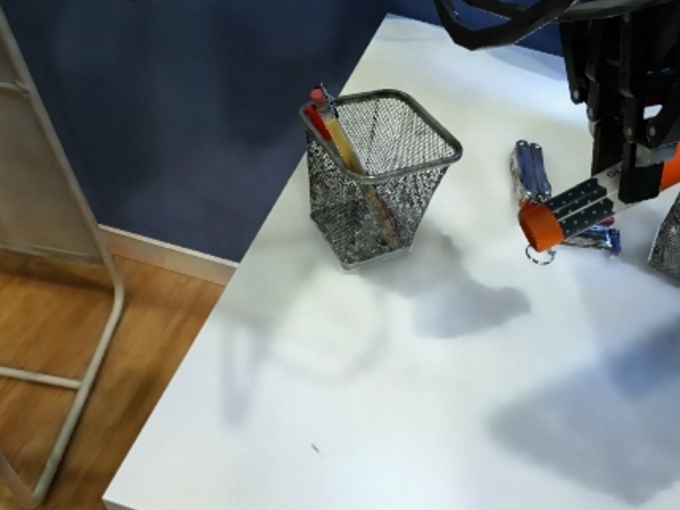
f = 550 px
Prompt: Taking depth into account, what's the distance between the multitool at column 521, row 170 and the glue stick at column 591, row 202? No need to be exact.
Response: I get 24 cm.

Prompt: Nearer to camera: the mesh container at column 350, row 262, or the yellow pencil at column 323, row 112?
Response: The yellow pencil sits closer.

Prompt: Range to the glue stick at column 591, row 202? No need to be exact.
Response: Depth: 32 cm.

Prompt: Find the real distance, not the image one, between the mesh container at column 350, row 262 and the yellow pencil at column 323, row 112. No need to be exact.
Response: Close to 15 cm.

